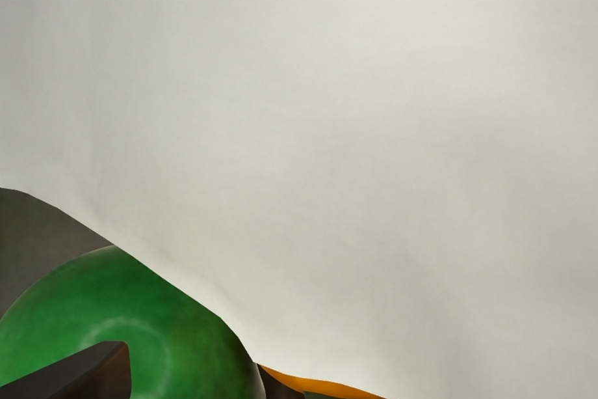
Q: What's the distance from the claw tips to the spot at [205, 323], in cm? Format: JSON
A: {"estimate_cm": 6.7}
